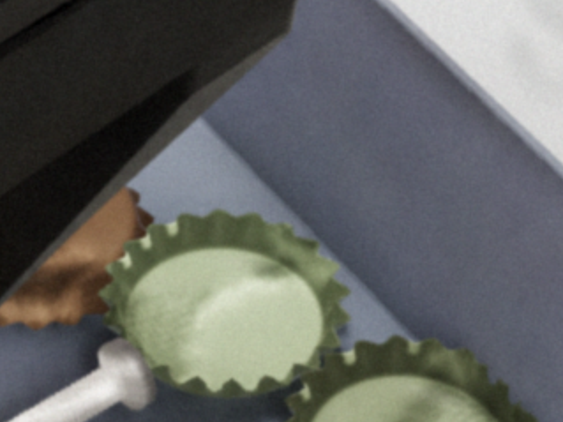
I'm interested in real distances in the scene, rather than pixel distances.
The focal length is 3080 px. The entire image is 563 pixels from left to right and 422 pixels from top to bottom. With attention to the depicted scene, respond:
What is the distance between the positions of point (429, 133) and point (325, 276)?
0.03 meters

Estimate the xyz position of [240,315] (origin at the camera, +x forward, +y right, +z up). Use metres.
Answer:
(0.401, -0.005, -0.014)

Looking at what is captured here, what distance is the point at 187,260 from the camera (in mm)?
406

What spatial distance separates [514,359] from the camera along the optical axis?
38.5cm

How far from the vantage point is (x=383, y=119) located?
39.4 centimetres

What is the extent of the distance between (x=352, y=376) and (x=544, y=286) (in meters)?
0.03

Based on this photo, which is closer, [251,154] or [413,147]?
[413,147]

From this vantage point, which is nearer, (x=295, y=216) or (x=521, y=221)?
(x=521, y=221)

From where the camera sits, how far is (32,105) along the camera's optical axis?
304 mm

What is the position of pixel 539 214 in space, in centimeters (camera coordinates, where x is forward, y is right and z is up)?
(37.3, 3.1, 0.0)

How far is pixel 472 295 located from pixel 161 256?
0.142 feet

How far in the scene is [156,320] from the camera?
39.9 centimetres

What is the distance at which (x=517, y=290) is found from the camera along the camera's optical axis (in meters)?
0.38

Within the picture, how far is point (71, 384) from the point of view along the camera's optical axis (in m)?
0.39

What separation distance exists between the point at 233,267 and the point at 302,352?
0.02m

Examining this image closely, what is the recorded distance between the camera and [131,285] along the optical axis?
40.1 centimetres
